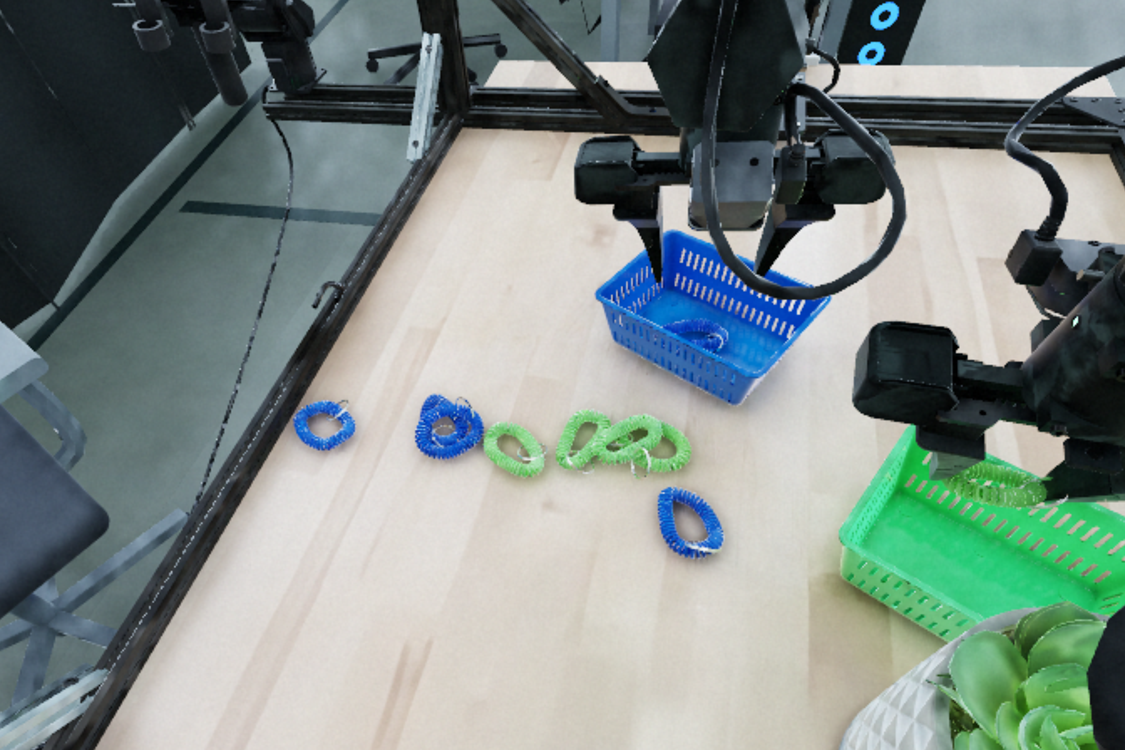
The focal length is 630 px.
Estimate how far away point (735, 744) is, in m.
0.369
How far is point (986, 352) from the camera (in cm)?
52.1
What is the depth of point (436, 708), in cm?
39.9
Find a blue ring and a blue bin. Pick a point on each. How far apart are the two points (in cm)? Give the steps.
Blue ring: pixel (302, 414), depth: about 54.8 cm
Blue bin: pixel (724, 382), depth: about 49.1 cm
Offset in the image plane: about 34.9 cm
Depth offset = 54.8 - 49.1 = 5.7 cm
Distance = sqrt(offset in the image plane^2 + depth offset^2) = sqrt(34.9^2 + 5.7^2) = 35.4 cm
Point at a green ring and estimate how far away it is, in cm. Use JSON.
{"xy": [1033, 494], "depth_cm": 33.9}
